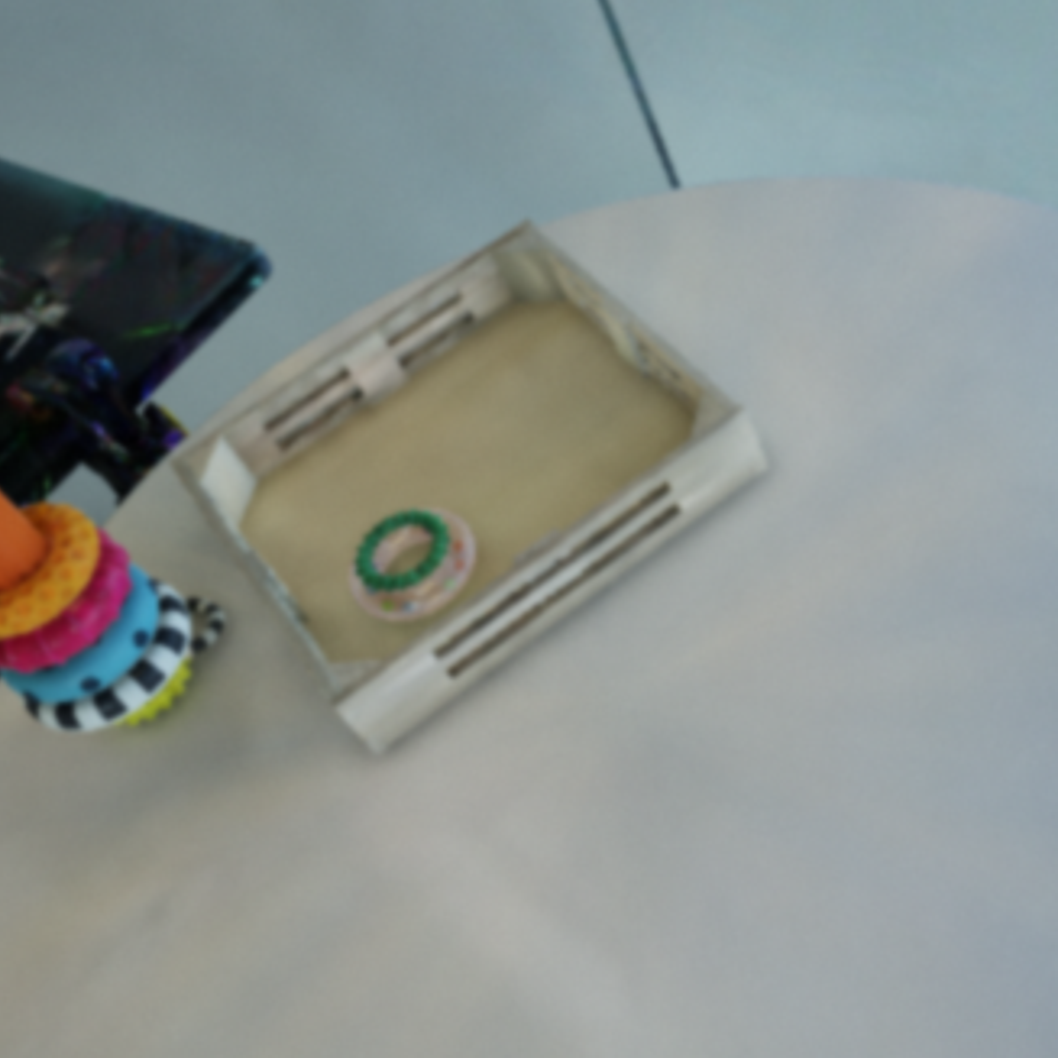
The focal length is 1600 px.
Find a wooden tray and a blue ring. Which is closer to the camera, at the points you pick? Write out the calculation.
Wooden tray: at (561, 399), depth ≈ 109.5 cm
Blue ring: at (131, 635), depth ≈ 89.7 cm
Comparison: 89.7 < 109.5
Closer to the camera: blue ring
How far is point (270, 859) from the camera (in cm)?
93.7
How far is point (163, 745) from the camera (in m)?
1.011
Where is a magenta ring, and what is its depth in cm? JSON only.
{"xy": [63, 629], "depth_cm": 86.8}
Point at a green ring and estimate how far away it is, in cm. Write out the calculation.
Position in the image: (412, 577)
Edge pixels: (356, 574), (449, 527)
Apparent size = √((449 - 356)² + (574 - 527)²) = 104 px
Physical size ≈ 6.4 cm
Distance = focal length × physical size / apparent size = 1600 × 6.4 / 104 = 98.5 cm
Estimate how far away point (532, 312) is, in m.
1.157
